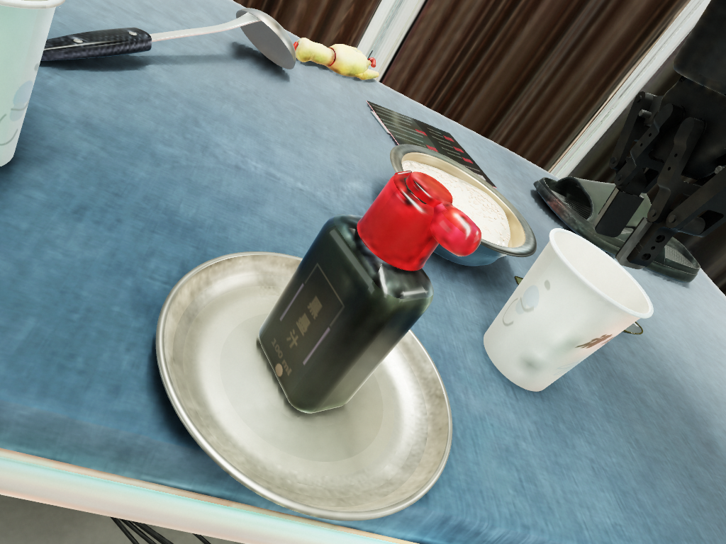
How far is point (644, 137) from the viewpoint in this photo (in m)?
0.370

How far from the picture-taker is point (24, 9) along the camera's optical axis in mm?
191

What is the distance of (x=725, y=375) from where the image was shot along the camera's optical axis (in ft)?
1.714

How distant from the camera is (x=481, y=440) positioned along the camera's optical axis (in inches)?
10.39

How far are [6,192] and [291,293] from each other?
135 mm

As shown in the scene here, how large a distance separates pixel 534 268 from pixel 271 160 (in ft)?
0.644

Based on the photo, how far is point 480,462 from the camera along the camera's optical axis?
25.1 centimetres

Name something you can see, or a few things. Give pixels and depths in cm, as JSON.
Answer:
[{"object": "silver ladle", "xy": [276, 38], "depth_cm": 51.8}, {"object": "white paper cup", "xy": [573, 282], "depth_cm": 27.8}, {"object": "yellow rubber chicken", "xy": [336, 54], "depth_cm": 60.3}, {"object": "dark bottle", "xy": [313, 320], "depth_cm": 20.1}, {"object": "metal bowl", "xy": [488, 251], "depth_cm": 37.4}]

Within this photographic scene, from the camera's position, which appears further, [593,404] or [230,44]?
[230,44]

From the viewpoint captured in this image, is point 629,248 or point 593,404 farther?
point 629,248

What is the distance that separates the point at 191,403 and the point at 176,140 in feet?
0.649

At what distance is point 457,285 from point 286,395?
0.637ft

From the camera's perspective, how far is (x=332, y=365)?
196 millimetres

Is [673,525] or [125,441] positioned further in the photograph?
[673,525]

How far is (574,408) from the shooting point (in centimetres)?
33.2

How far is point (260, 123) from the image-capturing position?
41.0cm

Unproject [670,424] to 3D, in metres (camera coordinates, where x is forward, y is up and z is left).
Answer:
(0.382, -0.113, -0.227)

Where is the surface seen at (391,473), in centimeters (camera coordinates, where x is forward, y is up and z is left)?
(21.6, -8.4, -1.2)
